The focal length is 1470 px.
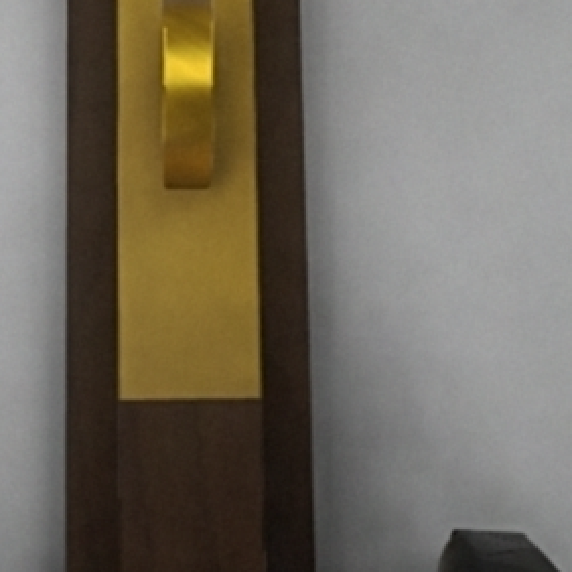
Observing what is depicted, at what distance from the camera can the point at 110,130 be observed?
0.135 m

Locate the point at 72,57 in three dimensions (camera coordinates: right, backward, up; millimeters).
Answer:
(-20, -135, 21)

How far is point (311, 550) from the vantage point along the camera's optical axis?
13.0 centimetres

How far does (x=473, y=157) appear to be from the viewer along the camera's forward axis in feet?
0.467

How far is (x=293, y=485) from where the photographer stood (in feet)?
0.428

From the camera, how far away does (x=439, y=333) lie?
13.9cm

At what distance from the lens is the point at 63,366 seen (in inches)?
5.35

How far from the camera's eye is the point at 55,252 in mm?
138

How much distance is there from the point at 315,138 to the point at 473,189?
16 millimetres

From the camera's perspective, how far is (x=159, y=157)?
12.6 centimetres

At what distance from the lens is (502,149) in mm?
143

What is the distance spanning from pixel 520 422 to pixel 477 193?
2.2 centimetres

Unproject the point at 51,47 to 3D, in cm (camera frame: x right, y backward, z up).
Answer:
(-2.3, -14.1, 2.3)

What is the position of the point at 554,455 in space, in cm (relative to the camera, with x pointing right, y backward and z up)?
(2.5, -13.8, -1.6)
